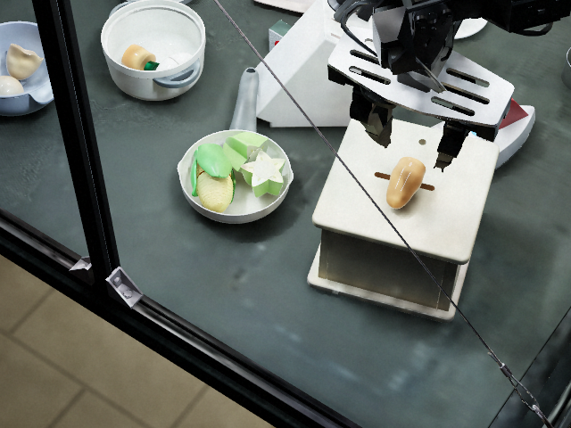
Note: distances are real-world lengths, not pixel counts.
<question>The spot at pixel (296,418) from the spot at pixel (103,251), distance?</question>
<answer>0.24 m</answer>
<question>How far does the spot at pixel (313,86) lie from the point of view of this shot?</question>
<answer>1.23 m</answer>
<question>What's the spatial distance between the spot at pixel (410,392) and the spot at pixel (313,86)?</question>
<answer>0.35 m</answer>
